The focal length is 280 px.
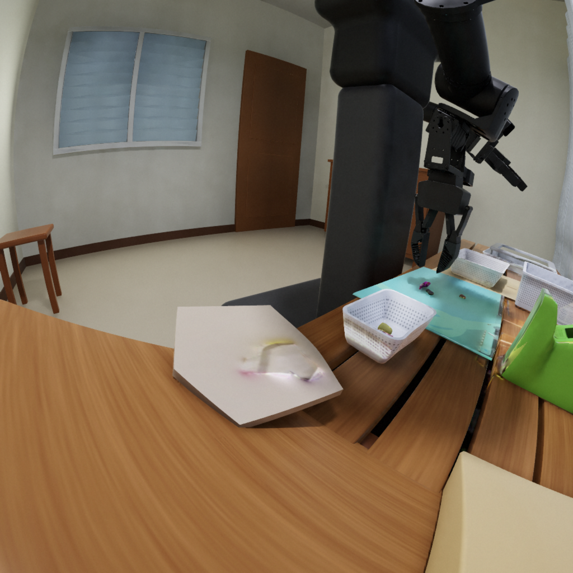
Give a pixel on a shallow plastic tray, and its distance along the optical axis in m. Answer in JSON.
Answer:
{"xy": [493, 248], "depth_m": 0.702}

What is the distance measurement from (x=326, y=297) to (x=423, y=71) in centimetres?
57.4

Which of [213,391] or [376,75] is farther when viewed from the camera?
[376,75]

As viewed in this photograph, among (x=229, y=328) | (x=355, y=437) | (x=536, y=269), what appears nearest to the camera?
(x=355, y=437)

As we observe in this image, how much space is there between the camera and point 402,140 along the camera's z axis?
0.47 metres

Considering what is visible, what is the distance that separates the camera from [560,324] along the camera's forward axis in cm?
34.6

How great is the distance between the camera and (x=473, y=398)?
21.5cm

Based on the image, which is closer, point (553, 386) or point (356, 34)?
point (553, 386)

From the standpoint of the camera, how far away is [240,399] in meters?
0.15

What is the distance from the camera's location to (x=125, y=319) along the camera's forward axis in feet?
3.64

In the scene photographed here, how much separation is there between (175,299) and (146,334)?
33.4 centimetres

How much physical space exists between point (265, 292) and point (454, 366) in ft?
2.20

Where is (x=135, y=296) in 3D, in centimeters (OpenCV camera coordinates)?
(-79.7, 5.2, 132.7)

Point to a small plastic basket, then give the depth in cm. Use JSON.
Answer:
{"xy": [405, 309], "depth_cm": 32.1}

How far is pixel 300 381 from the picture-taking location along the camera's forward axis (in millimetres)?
192

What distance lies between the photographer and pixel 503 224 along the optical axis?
67.83 inches

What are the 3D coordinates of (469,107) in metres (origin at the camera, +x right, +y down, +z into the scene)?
(0.281, -0.275, 0.301)

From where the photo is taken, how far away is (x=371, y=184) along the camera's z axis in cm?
48.4

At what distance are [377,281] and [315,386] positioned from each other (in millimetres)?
429
